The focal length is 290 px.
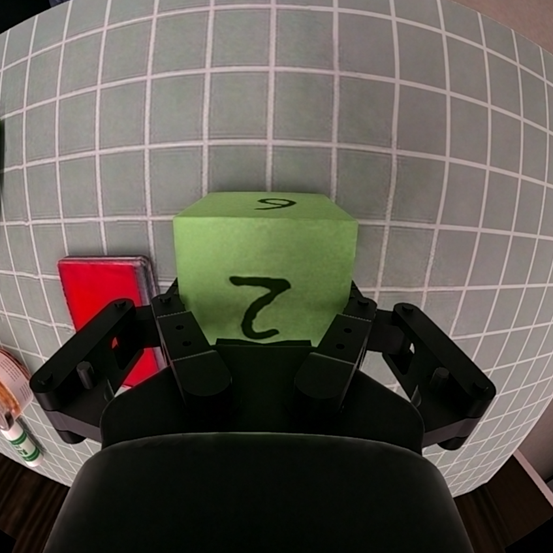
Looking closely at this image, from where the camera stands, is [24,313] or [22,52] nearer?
[22,52]

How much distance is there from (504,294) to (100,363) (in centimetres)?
29.3

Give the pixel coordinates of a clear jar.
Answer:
[13,386]

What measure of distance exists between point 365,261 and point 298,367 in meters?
0.13

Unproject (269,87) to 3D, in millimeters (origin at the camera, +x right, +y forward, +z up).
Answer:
(-3, 147, 113)

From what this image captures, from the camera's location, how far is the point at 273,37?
134 millimetres

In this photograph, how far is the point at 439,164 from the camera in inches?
6.50

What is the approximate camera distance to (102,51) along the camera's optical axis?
0.13m

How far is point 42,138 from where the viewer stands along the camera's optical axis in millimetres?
148

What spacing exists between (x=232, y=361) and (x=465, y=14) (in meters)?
0.27

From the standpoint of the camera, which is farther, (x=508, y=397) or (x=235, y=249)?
(x=508, y=397)

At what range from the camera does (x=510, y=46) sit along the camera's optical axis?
0.12 metres

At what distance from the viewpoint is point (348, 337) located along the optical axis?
0.274 feet

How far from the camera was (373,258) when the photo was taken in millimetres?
190

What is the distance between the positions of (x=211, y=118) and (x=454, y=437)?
7.60 inches

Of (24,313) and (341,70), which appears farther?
(24,313)

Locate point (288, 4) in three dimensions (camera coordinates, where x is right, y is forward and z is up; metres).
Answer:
(0.010, 0.124, 0.170)

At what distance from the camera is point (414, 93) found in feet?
0.48
